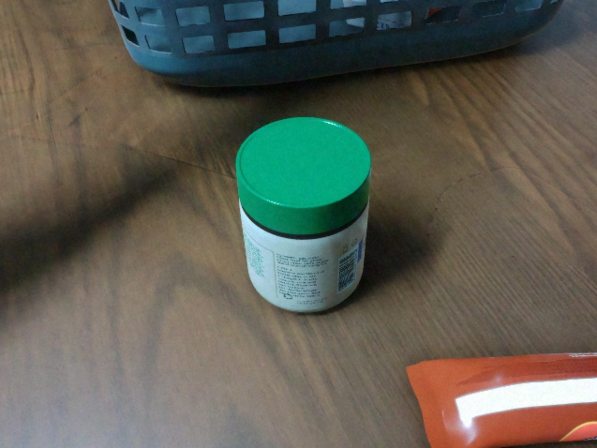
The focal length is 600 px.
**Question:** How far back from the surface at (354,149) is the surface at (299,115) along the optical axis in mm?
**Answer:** 158 millimeters

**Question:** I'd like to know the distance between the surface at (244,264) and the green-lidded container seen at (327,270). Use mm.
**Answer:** 72 millimeters

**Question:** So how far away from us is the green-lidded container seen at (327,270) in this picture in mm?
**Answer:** 297 millimeters

